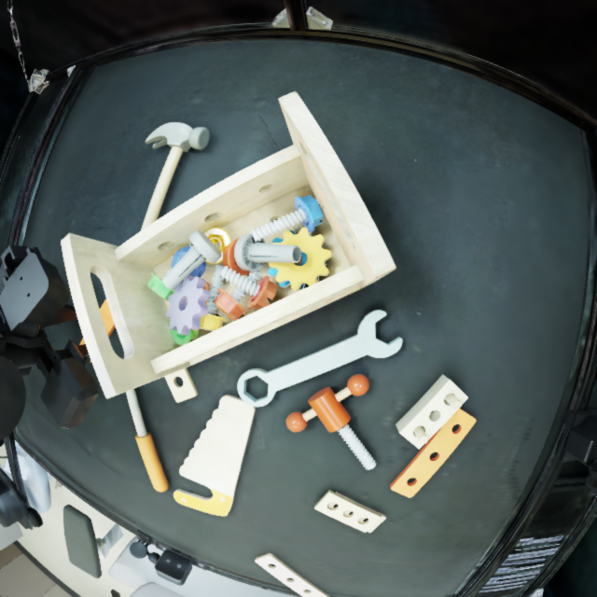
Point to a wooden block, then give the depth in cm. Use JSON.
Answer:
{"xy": [336, 511], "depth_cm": 26.0}

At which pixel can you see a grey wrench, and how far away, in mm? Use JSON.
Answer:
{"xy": [367, 344], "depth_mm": 260}

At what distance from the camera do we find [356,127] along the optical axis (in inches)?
10.73

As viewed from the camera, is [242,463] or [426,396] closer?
[426,396]

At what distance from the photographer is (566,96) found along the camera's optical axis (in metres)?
0.213

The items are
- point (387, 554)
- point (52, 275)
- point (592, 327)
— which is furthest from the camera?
point (387, 554)

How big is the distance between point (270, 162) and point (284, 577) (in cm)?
47.9

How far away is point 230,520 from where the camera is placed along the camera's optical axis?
28.7cm

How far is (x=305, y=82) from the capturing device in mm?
280

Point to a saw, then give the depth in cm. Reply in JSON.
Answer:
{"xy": [207, 456], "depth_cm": 28.5}

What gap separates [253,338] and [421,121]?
0.945 ft

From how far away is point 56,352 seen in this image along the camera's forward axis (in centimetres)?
19.8

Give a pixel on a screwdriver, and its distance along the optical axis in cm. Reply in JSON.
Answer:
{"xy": [150, 456], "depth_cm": 28.3}

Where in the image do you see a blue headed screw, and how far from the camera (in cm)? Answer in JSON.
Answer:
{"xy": [315, 216], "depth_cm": 24.1}

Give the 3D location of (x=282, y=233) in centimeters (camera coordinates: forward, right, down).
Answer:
(26.9, -1.5, -6.0)

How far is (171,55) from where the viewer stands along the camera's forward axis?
0.309 m

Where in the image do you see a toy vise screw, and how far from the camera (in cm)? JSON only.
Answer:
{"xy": [340, 418], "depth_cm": 24.9}

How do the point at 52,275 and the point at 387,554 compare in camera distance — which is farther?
the point at 387,554

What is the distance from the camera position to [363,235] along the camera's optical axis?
146 mm

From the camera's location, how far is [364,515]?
0.839 feet

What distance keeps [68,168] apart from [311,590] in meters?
0.708

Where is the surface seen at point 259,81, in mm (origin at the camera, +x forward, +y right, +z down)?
(288, -46, -260)

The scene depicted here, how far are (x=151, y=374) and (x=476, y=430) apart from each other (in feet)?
1.038
